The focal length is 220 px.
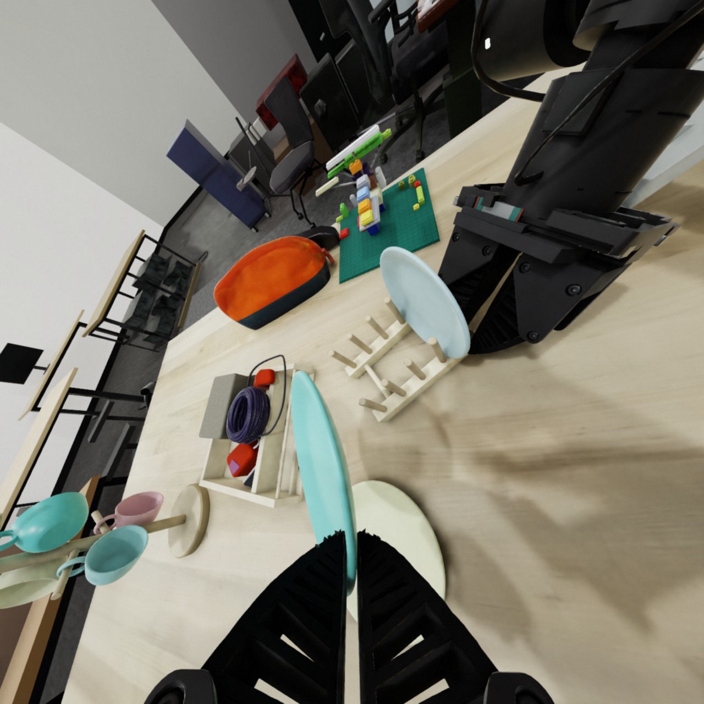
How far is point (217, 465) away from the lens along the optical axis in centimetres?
34.3

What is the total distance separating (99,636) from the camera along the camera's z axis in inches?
15.40

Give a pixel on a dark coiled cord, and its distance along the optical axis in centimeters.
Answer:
[255, 410], 27.4 centimeters

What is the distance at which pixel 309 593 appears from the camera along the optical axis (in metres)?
0.07

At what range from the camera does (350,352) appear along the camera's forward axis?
302mm

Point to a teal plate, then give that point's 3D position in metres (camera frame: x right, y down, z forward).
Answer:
[317,416], at (-0.021, 0.039, 0.132)

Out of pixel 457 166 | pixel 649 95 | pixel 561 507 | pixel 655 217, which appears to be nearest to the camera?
pixel 649 95

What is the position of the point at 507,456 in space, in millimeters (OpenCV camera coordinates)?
(130, 87, 180)

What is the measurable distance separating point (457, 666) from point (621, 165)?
0.20 metres

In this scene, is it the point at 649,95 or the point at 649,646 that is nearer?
the point at 649,95

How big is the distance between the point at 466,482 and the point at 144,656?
544mm

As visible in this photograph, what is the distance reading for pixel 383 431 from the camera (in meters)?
0.24

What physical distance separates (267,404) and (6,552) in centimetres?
160.3

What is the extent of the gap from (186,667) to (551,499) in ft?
1.57

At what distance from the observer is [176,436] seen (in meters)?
0.48

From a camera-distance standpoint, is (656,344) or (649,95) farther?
(656,344)

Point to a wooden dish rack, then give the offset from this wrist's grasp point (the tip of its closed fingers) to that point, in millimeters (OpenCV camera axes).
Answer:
[396, 401], offset (46, -29, 129)

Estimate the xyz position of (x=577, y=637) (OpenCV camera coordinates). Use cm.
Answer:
(14.2, 17.9, 13.5)

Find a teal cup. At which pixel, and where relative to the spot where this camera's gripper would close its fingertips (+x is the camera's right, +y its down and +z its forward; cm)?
[45,522], offset (-33.2, 10.4, 13.8)

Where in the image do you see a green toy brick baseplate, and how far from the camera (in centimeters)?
(382, 227), 34.6 centimeters

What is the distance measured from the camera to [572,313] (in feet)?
0.49

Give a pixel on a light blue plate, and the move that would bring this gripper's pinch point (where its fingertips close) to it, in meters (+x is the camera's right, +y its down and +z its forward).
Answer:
(407,287), offset (0.053, -0.142, 0.109)

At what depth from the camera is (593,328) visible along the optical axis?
178mm
